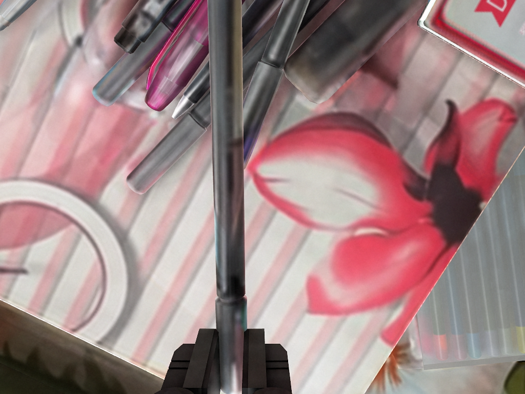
Along where the gripper points, the separation between its tips and the dark grey case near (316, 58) is 5.1 cm.
Along where the gripper points, the separation between its tips and the magenta pen near (187, 58) is 4.7 cm.
Along where the gripper points, the separation between its tips and the dark grey pen near (144, 174) is 5.1 cm.
Along where the gripper points, the separation between its tips and the black dotted pen near (140, 15) is 4.5 cm.
The horizontal offset in the image from the tool tip to the black dotted pen near (140, 15) is 3.4 cm to the left.
